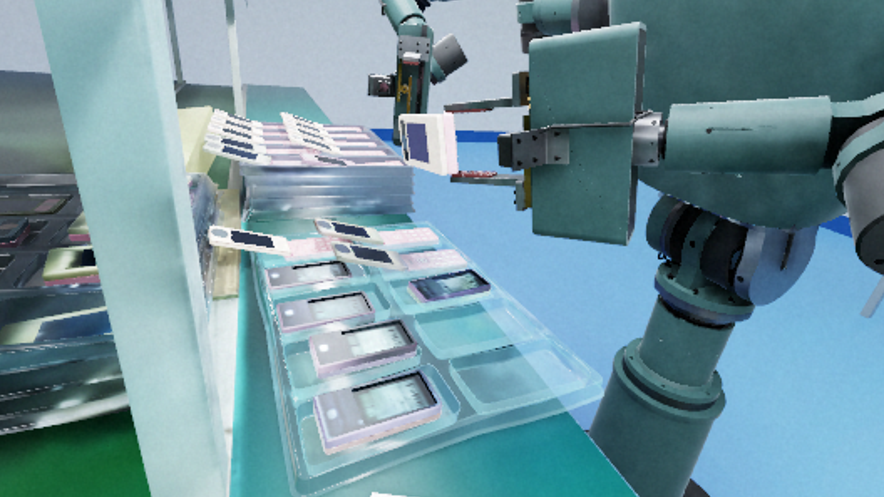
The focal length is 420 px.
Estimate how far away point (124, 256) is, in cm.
21.9
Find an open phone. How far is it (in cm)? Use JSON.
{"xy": [354, 250], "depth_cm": 59.8}
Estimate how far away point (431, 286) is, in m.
0.568
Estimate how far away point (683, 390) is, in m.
0.599
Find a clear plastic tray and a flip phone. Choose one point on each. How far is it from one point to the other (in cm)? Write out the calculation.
Clear plastic tray: pixel (488, 385), depth ≈ 43.7 cm
Flip phone: pixel (422, 151), depth ≈ 41.2 cm
Offset in the image plane ≈ 24.6 cm
Depth offset = 43.7 - 41.2 = 2.5 cm
Straight-line distance = √(offset in the image plane² + depth offset²) = √(24.6² + 2.5²) = 24.7 cm
